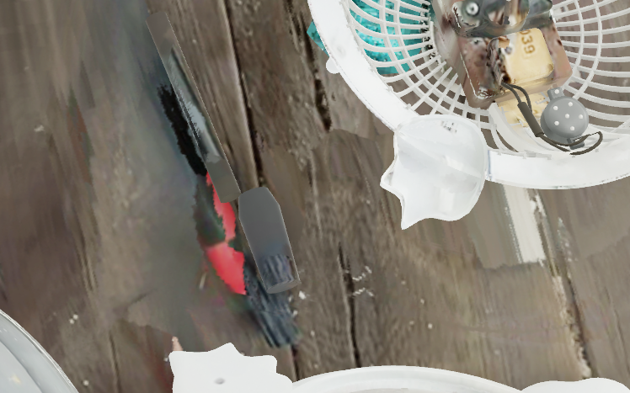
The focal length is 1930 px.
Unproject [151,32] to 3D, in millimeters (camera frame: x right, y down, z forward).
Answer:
(-87, -88, 1029)

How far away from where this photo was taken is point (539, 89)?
1.018 metres

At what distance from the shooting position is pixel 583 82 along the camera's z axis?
1028 millimetres

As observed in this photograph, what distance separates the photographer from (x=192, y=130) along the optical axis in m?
1.011

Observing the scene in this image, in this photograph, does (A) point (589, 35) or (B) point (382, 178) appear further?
(A) point (589, 35)

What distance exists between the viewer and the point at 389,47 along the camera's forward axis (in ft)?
3.309

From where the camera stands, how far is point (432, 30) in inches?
40.39

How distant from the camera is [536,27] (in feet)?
3.334

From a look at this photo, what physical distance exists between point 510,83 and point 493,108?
1.8 cm

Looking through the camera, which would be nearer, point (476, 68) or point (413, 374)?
point (413, 374)

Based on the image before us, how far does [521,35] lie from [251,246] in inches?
7.01

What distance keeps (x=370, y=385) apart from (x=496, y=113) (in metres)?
0.168

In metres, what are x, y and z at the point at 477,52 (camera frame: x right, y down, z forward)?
(0.085, -0.075, 1.005)

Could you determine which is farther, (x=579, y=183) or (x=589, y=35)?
(x=589, y=35)

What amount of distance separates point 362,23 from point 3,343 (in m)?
0.349

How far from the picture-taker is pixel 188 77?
1.018 meters

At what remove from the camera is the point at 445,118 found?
930mm
